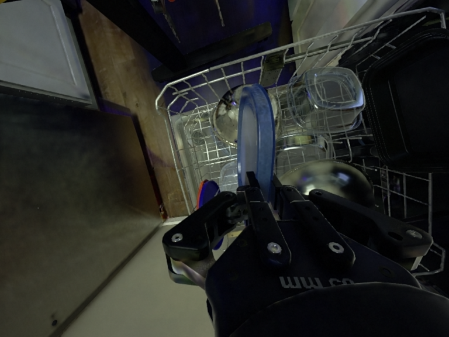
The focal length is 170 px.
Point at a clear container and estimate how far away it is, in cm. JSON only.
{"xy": [318, 100], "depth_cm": 36.9}
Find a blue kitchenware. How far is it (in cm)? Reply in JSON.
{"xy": [260, 142], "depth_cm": 13.8}
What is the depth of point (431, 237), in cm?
7.9
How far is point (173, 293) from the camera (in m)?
0.588
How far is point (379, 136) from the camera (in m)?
0.379
